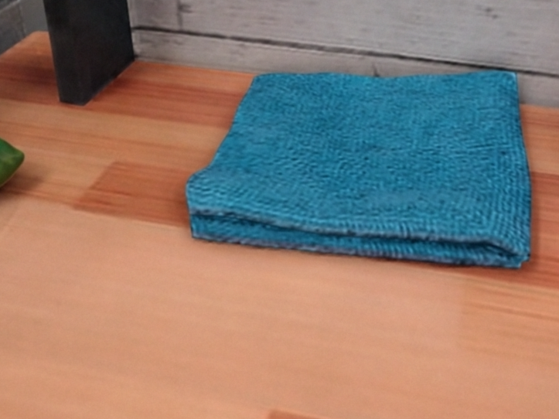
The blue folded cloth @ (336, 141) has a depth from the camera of 26 cm.
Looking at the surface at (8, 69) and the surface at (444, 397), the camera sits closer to the surface at (444, 397).
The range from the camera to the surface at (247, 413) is 17 cm.
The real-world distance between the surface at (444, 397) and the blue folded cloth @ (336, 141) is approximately 11 cm.
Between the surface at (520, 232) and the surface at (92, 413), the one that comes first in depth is the surface at (92, 413).
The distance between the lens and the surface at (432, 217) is 22 cm.
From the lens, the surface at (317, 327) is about 19 cm away.
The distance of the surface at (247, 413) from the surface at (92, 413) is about 4 cm.
